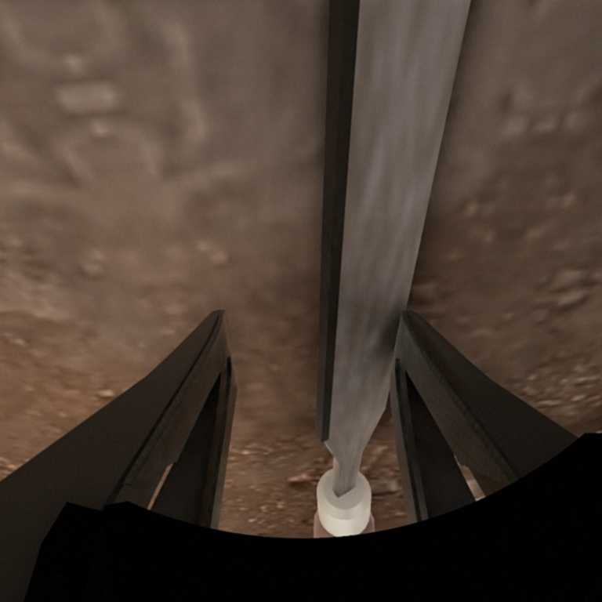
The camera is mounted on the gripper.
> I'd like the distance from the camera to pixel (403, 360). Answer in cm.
9.9 centimeters.
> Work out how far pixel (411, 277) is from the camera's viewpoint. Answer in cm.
10.1 centimeters.
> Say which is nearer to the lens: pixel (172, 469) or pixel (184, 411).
Pixel (184, 411).
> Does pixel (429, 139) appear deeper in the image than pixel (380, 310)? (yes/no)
No.
